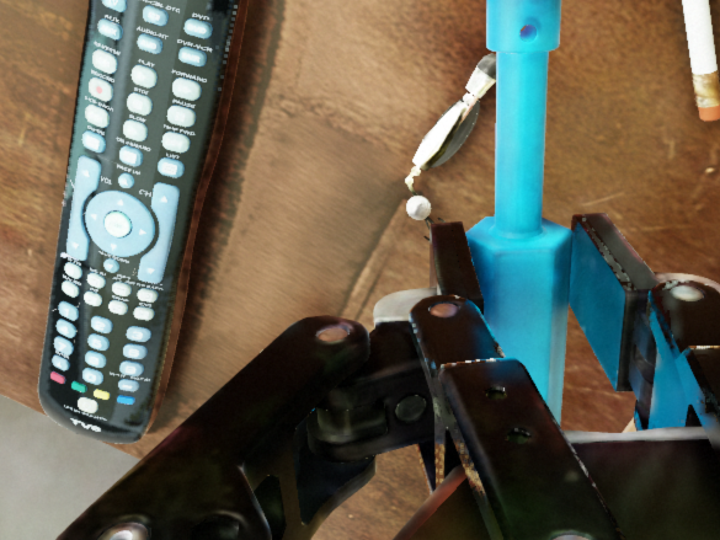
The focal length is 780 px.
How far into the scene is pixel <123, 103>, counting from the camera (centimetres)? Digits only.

26.3

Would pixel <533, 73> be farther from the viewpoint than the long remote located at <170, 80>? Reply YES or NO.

NO

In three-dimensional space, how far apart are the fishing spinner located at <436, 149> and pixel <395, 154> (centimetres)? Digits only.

1.9

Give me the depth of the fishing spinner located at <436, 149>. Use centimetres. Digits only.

27.2

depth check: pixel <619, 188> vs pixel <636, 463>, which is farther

pixel <619, 188>

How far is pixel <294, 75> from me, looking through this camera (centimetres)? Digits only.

27.9

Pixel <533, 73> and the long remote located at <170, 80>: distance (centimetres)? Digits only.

14.7

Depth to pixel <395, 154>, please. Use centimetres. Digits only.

28.6

